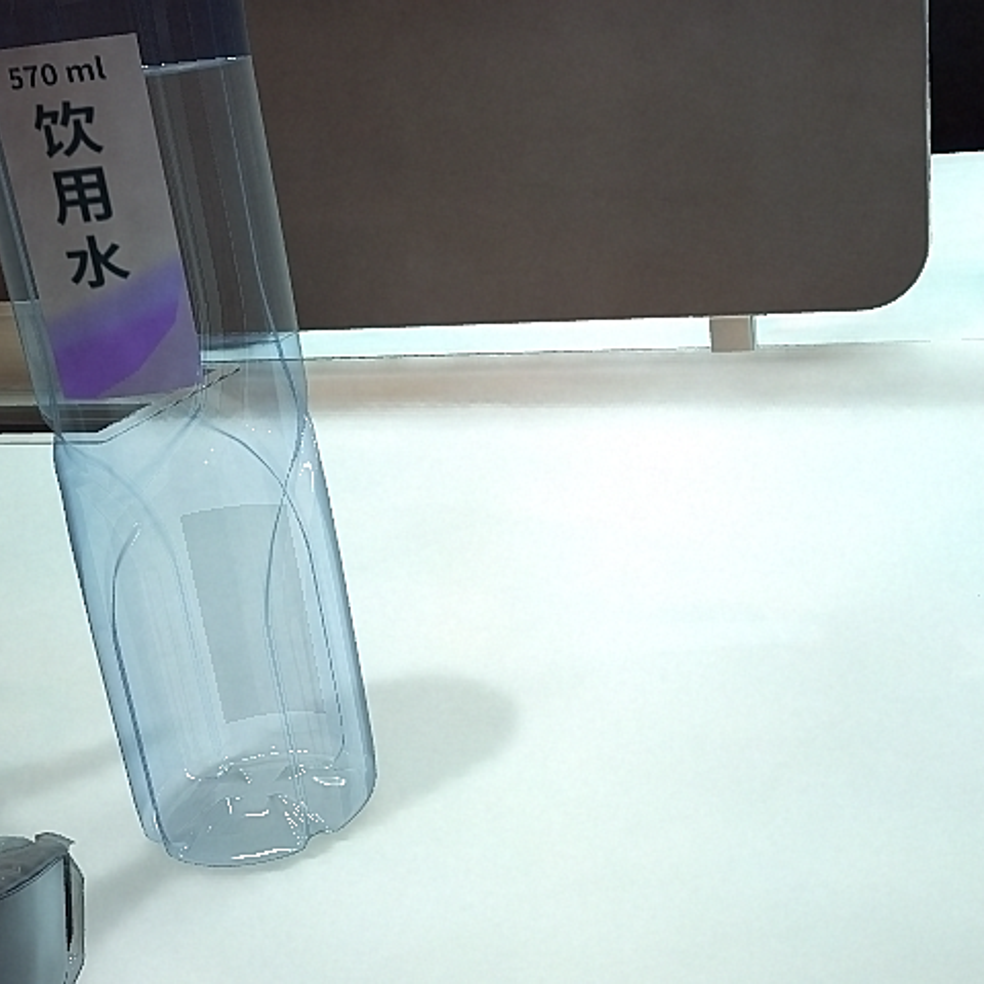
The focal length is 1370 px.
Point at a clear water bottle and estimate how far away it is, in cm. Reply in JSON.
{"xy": [158, 544], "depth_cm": 30.3}
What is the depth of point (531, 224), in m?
0.750
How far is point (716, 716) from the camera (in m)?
0.378
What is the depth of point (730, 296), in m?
0.729
